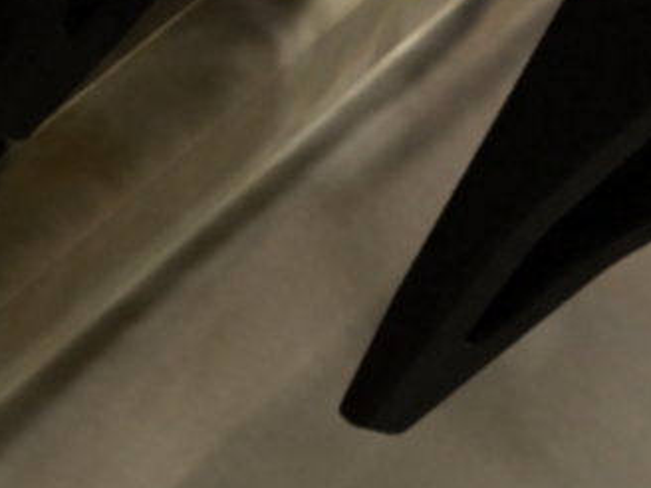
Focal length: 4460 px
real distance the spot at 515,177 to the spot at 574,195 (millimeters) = 8
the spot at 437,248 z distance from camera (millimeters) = 499
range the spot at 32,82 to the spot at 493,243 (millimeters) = 69
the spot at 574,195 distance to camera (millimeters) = 496
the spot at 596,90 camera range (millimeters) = 484
